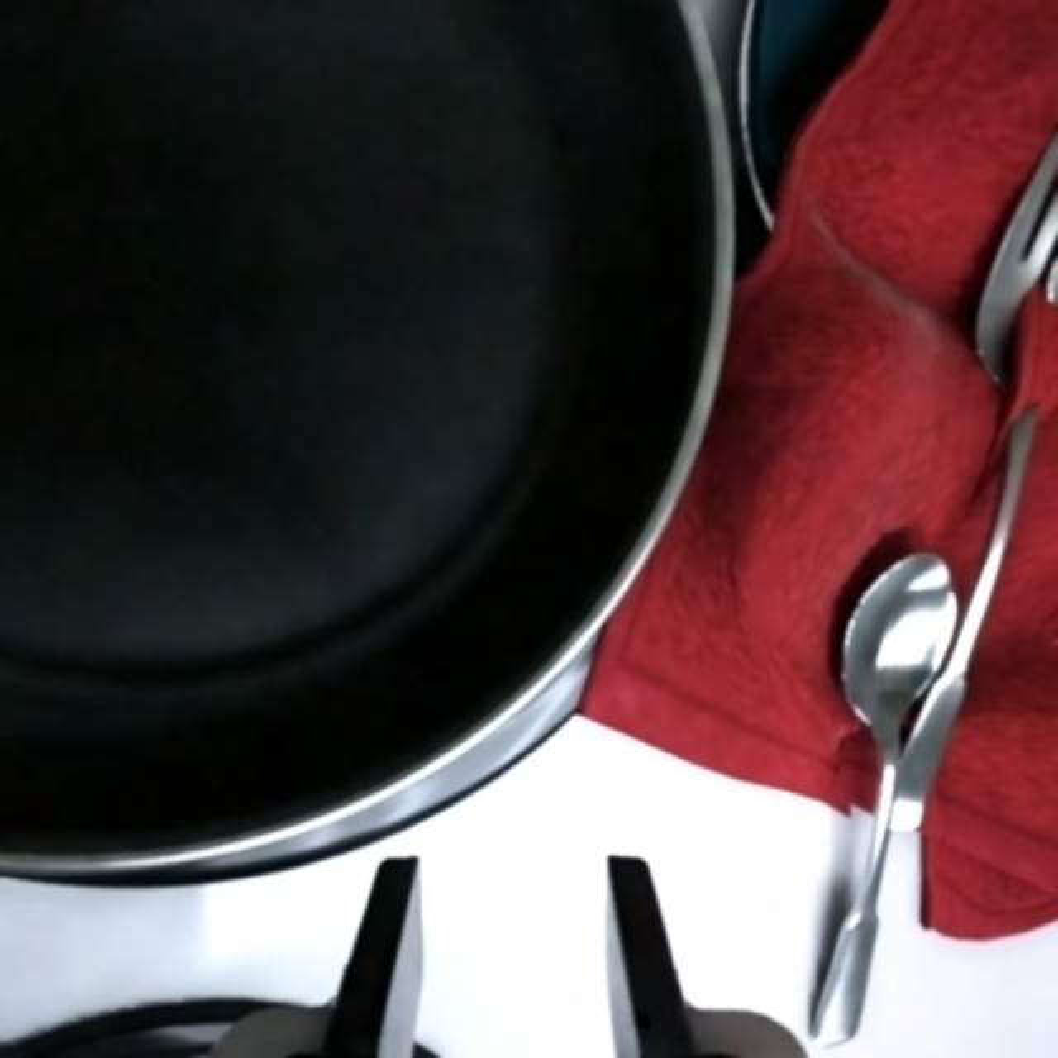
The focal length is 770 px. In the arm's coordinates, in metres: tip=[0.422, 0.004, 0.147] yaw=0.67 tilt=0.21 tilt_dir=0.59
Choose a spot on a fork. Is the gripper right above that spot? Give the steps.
Fork: pixel (939, 718)
Where the gripper would land: (458, 707)
Offset right in the image ≈ 0.122 m
Offset up in the image ≈ -0.005 m
Image right, in the arm's axes = (cos(yaw), sin(yaw)) = (cos(0.67), sin(0.67)) = (0.784, 0.621)
Image up, in the arm's axes = (-sin(yaw), cos(yaw)) = (-0.621, 0.784)
Move = offset right × image right + offset up × image up = 0.122 × (0.784, 0.621) + (-0.005) × (-0.621, 0.784) = (0.099, 0.072) m
New position = tip + move = (0.422, 0.004) + (0.099, 0.072) = (0.521, 0.076) m
Distance to move = √(0.099² + 0.072²) = 0.122 m
Lined up (within 0.02 m)? 0.122 ≥ 0.02, so no
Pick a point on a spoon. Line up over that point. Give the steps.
Spoon: pixel (906, 627)
Where the gripper would land: (458, 707)
Offset right in the image ≈ 0.113 m
Offset up in the image ≈ 0.019 m
Image right, in the arm's axes = (cos(yaw), sin(yaw)) = (cos(0.67), sin(0.67)) = (0.784, 0.621)
Image up, in the arm's axes = (-sin(yaw), cos(yaw)) = (-0.621, 0.784)
Move = offset right × image right + offset up × image up = 0.113 × (0.784, 0.621) + 0.019 × (-0.621, 0.784) = (0.077, 0.085) m
New position = tip + move = (0.422, 0.004) + (0.077, 0.085) = (0.499, 0.089) m
Distance to move = √(0.077² + 0.085²) = 0.115 m
Lined up before the move (within 0.02 m)? 0.115 ≥ 0.02, so no
